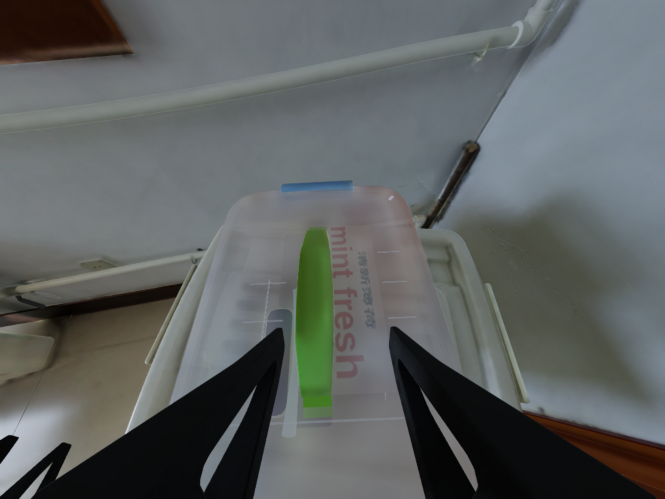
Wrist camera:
What's the along-axis gap between the gripper tips and the small clear box at (307, 187)? Give it in cm. around 15.1 cm
Which way should you move, and how far in each direction, so you point directly at the white storage box at (504, 336)? Give it in cm. right by 25.0 cm, down by 14.1 cm
How far do the fingertips need to slide left or right to match up with the small clear box at (307, 187)? Give it in cm. left by 3.2 cm
I need to know which of the spot at (459, 355) and the spot at (471, 268) is closer to the gripper fingertips. the spot at (459, 355)
What's the forward offset of the white storage box at (504, 336) from the fingertips along the tool axis? Give it in cm. around 14.5 cm
How distant is the spot at (310, 270) from the gripper fingertips? Give it in cm. around 6.2 cm
